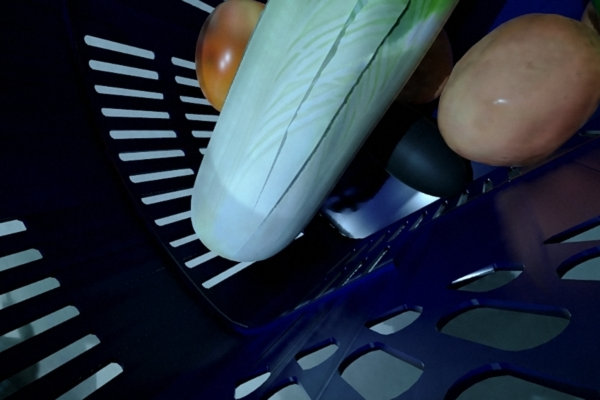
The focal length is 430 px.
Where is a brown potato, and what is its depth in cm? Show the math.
Pixel: (538, 99)
Edge pixels: (478, 41), (568, 140)
Span in the image = √((568 - 478)² + (140 - 41)²) = 134 px
Real span ≈ 6.4 cm
Distance from the camera = focal length · real span / span in the image = 430 · 6.4 / 134 = 20.5 cm
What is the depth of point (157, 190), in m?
0.26
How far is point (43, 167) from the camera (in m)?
0.21
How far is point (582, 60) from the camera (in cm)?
18.8
